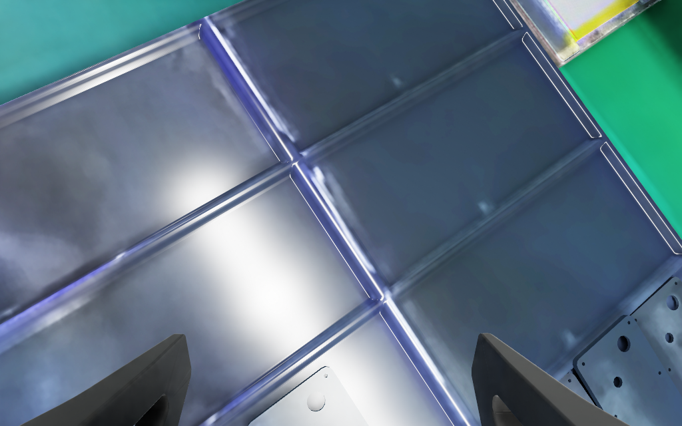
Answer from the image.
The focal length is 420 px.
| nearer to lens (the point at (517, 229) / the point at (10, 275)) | point at (10, 275) |
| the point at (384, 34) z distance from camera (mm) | 240 |
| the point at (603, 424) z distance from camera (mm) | 66 |
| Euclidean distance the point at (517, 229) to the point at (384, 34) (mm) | 133 |
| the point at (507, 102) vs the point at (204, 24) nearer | point at (204, 24) |
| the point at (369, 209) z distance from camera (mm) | 217 |
